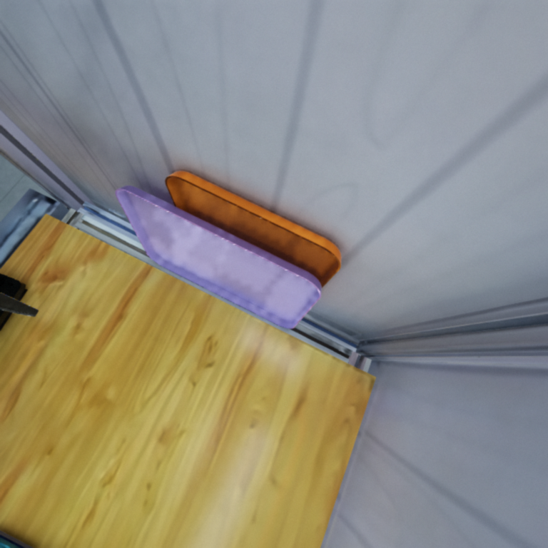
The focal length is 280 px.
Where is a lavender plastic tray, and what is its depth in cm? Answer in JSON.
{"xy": [215, 269], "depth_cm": 46.5}
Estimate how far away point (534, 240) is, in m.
0.18
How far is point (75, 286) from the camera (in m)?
0.49
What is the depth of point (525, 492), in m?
0.22
